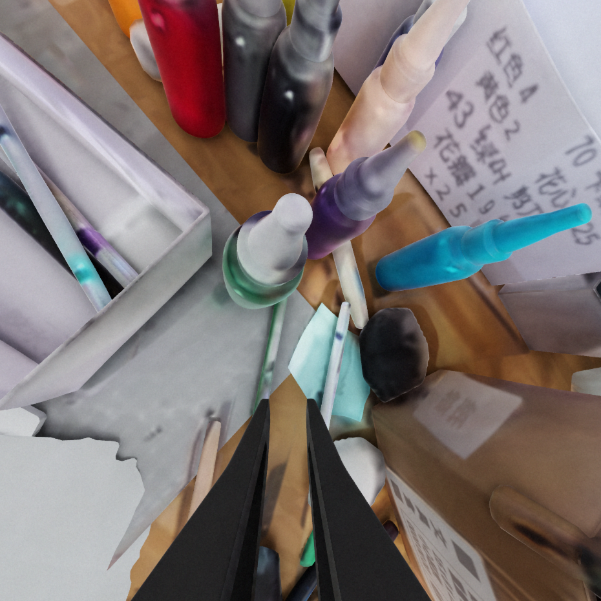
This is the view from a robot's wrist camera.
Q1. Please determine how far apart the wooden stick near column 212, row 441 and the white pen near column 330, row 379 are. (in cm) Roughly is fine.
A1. About 9 centimetres

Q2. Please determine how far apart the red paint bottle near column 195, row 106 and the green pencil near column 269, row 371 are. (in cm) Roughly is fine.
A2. About 16 centimetres

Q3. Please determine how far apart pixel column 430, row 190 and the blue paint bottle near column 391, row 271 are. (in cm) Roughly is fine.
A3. About 9 centimetres

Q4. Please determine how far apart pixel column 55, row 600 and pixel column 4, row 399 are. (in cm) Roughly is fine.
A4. About 14 centimetres

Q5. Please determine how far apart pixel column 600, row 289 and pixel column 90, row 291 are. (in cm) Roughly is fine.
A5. About 34 centimetres

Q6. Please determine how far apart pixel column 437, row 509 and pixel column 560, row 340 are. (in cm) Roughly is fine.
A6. About 19 centimetres

